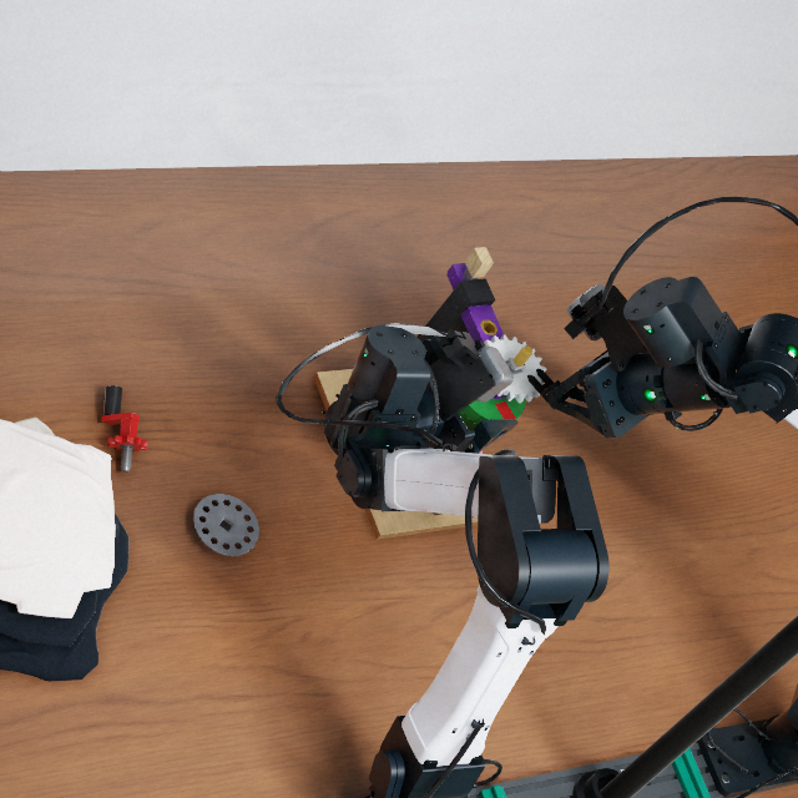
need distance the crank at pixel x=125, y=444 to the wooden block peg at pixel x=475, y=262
about 0.39 meters
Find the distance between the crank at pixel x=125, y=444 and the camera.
about 2.31 meters
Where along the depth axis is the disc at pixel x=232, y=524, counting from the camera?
about 2.32 meters
